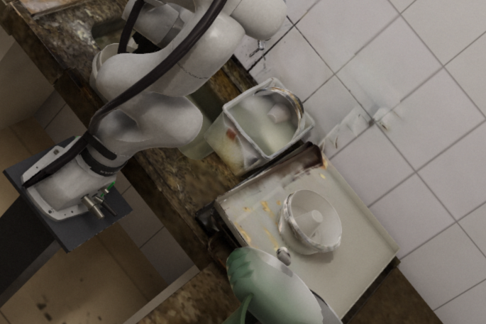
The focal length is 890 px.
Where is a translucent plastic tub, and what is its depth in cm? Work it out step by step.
Pixel: (251, 129)
Opposite edges: (233, 98), (279, 153)
Span in the image = √((279 - 233)² + (153 - 98)²) = 72 px
True span ≈ 20.5 cm
Depth = focal length · true span / span in the image = 890 · 20.5 / 72 = 253.4 cm
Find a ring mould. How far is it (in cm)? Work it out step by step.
Pixel: (315, 222)
Opposite edges: (294, 192), (337, 247)
Span in the image = √((337 - 294)² + (247 - 192)²) = 70 px
True span ≈ 18.9 cm
Depth = focal length · true span / span in the image = 890 · 18.9 / 70 = 240.3 cm
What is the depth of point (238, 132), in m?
2.48
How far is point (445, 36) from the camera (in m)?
2.45
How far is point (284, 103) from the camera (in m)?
2.69
